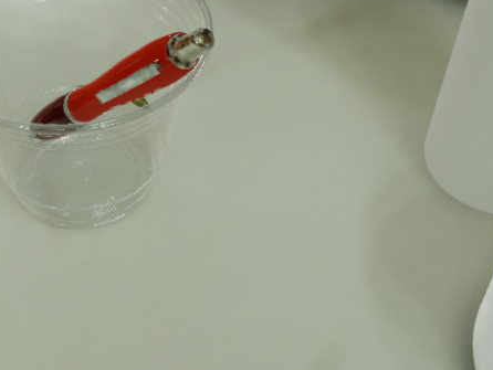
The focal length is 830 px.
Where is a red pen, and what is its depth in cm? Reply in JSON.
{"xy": [176, 50], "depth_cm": 21.9}
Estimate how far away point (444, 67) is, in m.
0.371
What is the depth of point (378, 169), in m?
0.327
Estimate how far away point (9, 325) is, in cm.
27.7
